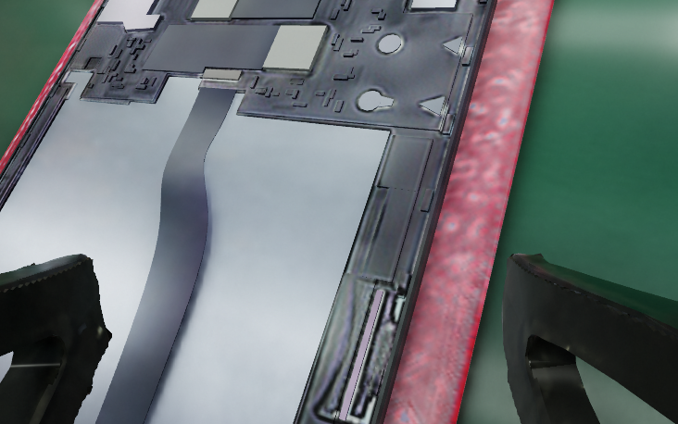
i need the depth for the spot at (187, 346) About 13.8 cm.
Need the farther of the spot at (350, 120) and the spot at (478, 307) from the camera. The spot at (350, 120).
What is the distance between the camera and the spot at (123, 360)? About 14.0 cm.
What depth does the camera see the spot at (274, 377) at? About 12.7 cm.
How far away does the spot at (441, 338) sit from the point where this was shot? About 12.2 cm.
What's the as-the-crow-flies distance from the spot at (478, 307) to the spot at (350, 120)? About 6.4 cm.
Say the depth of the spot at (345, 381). About 12.0 cm.
